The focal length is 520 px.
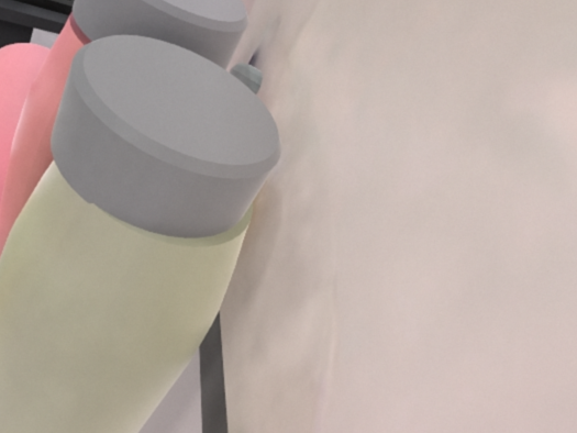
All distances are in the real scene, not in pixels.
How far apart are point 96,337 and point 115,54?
0.063 meters

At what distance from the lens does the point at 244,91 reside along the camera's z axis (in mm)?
129

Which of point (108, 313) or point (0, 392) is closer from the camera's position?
point (108, 313)

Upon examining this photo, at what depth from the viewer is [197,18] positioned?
0.139 meters

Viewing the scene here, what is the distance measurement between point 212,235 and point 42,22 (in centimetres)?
46.4

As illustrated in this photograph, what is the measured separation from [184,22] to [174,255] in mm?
66

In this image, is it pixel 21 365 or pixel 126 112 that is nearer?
pixel 126 112

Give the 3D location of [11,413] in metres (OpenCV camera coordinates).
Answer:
(-0.076, 0.054, 0.137)

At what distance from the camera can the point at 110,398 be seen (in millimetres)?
130

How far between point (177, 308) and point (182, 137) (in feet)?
0.135

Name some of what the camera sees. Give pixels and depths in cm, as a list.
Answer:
- standing green bottle (99, 323): 11.4 cm

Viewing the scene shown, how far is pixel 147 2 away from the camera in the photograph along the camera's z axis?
0.438ft

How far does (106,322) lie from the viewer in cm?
11.4

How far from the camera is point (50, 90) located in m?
0.153

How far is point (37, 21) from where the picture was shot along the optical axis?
1.568ft

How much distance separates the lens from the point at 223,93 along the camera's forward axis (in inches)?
4.82

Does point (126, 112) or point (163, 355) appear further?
point (163, 355)

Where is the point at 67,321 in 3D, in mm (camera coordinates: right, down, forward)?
(-50, 24, 114)
